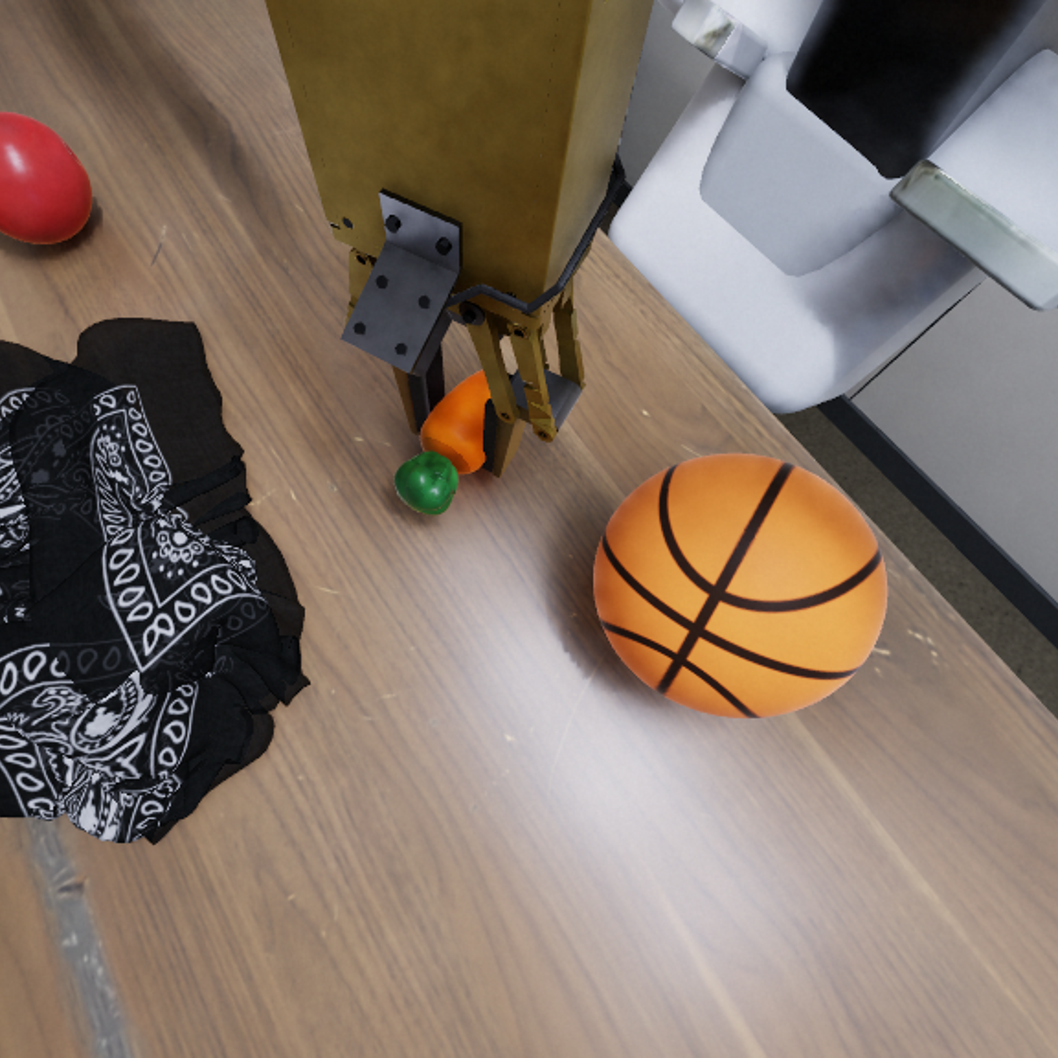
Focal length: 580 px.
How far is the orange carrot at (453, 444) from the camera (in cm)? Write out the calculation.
True size ≈ 3.8 cm
Opposite edges: (424, 422), (480, 464)
Size in pixels = √((480 − 424)² + (464 − 422)²) = 70 px
Distance from the camera = focal length × true size / size in pixels = 580 × 3.8 / 70 = 31.5 cm
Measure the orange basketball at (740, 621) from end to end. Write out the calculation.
True size ≈ 10.6 cm
Opposite edges: (740, 454), (740, 718)
Size in pixels = 718 − 454 = 264 px
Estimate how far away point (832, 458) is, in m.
1.28
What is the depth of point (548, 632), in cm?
31.8
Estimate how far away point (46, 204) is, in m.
0.38
